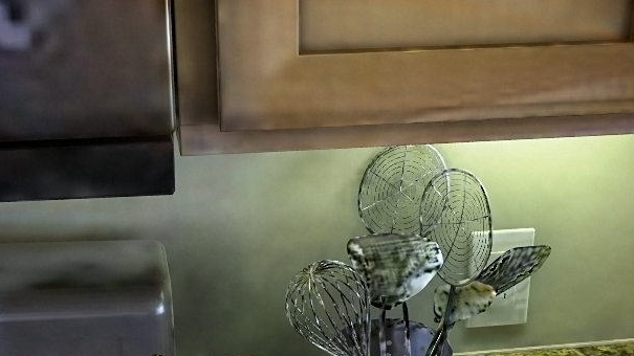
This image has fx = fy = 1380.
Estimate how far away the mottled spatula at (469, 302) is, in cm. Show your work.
Actual span ≈ 3.0 cm
Edges: (464, 285), (474, 315)
Span in pixels = sqrt((474 - 464)^2 + (315 - 285)^2) = 32 px
Distance = focal length * actual span / span in pixels = 1380 * 3.0 / 32 = 129.4 cm
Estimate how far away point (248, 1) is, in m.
0.939
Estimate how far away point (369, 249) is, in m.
1.323
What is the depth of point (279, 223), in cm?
138.7
